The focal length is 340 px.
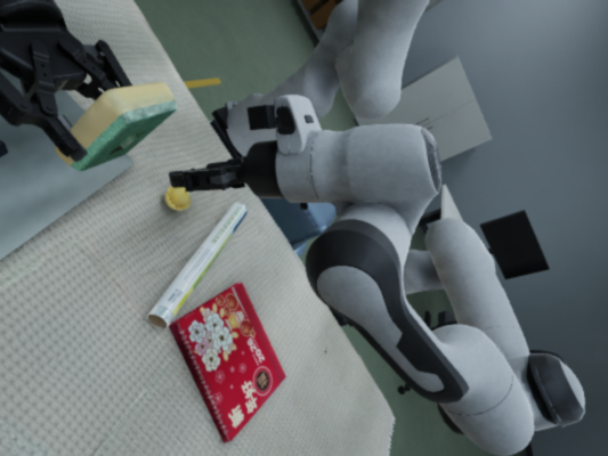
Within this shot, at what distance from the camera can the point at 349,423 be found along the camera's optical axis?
2.666ft

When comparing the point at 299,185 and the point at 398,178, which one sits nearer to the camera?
the point at 398,178

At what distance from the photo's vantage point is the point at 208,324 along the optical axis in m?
0.57

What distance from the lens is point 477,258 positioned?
71.4cm

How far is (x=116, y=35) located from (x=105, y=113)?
49.2 cm

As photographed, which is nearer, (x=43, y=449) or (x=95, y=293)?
(x=43, y=449)

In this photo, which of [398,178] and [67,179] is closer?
[398,178]

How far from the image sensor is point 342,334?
3.011 ft

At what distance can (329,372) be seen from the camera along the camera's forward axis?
81.6cm

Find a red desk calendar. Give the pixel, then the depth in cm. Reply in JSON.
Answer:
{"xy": [230, 332], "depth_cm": 60.3}

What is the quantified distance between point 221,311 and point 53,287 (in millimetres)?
254

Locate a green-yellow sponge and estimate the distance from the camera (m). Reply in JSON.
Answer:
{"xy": [145, 111], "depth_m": 0.298}

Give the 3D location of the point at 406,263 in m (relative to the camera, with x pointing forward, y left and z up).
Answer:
(0.838, -0.253, -0.088)

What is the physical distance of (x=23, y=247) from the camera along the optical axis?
1.377 feet

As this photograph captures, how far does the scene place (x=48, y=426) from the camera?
38.2 cm

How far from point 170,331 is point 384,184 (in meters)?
0.40

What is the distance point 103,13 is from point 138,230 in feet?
1.42

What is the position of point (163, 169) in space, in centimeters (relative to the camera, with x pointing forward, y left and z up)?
(63.0, 25.8, 10.9)

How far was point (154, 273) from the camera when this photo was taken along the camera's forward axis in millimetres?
545
